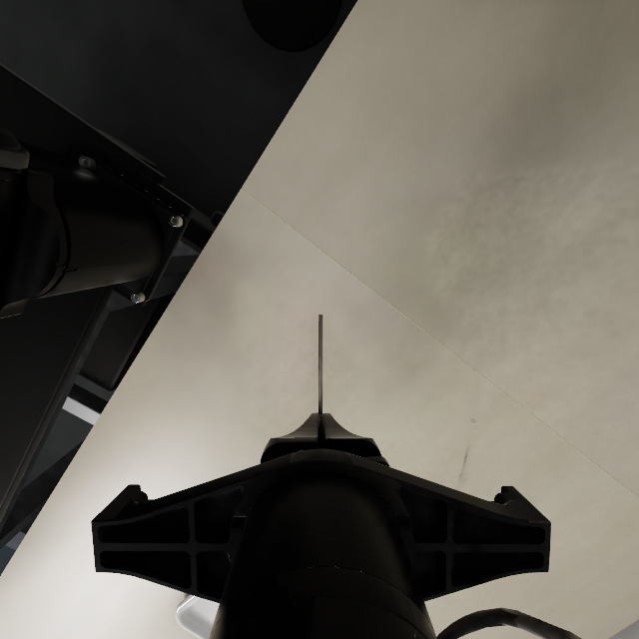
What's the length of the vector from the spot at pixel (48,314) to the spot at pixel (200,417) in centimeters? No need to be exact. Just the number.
16

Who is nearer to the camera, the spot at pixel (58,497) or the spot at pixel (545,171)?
spot at pixel (545,171)

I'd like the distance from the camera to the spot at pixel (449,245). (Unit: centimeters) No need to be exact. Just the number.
24

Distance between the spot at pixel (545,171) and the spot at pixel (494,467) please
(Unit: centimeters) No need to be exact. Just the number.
30

